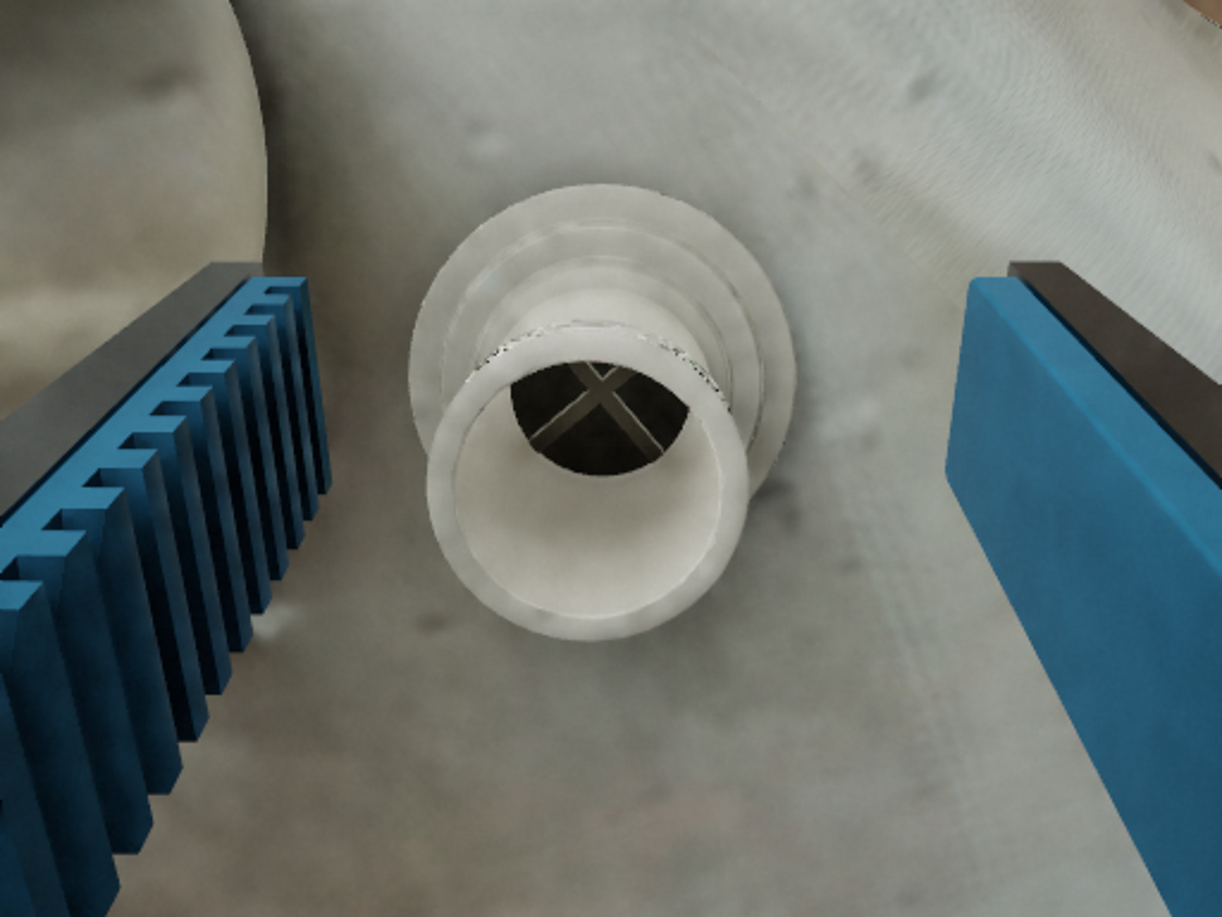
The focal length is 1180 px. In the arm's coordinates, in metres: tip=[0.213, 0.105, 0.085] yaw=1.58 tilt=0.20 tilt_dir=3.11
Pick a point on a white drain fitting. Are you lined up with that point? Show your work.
White drain fitting: at (554, 263)
Going straight down, the gripper lands at: (631, 345)
Gap right in the picture ≈ -0.009 m
Gap up in the picture ≈ 0.003 m
Picture right, in the arm's axes = (cos(yaw), sin(yaw)) = (cos(1.58), sin(1.58)) = (-0.009, 1.000)
Picture up, in the arm's axes = (-sin(yaw), cos(yaw)) = (-1.000, -0.009)
Move = gap right × picture right + gap up × picture up = -0.009 × (-0.009, 1.000) + 0.003 × (-1.000, -0.009) = (-0.003, -0.009) m
Target = tip + move = (0.213, 0.105) + (-0.003, -0.009) = (0.210, 0.096) m
Distance to move = √((-0.003)² + (-0.009)²) = 0.009 m
Lined up (within 0.02 m)? 0.009 < 0.02, so yes
